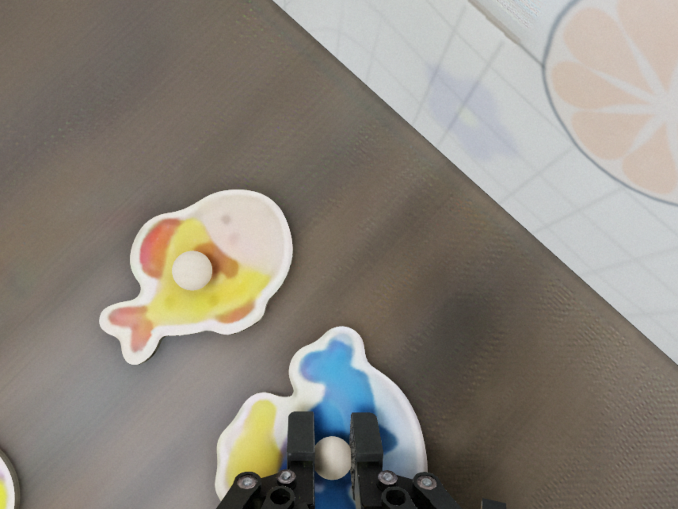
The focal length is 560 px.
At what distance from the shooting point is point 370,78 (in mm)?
635

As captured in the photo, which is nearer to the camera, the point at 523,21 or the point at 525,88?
the point at 523,21

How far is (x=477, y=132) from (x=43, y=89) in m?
0.413

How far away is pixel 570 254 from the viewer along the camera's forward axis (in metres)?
0.576

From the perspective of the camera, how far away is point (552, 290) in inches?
7.80

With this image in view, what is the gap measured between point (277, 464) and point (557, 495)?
3.64 inches

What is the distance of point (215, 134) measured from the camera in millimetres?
201

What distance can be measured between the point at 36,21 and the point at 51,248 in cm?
8.5

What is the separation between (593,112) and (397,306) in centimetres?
28.0

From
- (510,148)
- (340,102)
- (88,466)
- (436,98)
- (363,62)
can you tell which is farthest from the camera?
(363,62)

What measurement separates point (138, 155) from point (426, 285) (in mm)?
111

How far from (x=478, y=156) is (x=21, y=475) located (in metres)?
0.489

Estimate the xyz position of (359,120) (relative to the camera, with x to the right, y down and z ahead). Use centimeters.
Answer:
(0.7, -4.8, 20.5)

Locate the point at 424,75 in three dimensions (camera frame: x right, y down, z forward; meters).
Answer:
(0.080, -0.168, 0.538)

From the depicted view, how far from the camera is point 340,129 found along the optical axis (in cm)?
20.4

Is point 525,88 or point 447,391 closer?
point 447,391

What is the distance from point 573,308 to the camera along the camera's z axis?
197 mm

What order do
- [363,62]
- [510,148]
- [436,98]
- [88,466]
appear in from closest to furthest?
1. [88,466]
2. [510,148]
3. [436,98]
4. [363,62]

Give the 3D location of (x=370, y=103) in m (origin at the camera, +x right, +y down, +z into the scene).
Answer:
(0.011, -0.055, 0.206)

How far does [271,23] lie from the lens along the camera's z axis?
0.209m

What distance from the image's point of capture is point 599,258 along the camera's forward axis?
0.539m

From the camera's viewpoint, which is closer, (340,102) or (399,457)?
(399,457)

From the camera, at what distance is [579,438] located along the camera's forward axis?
0.622 ft
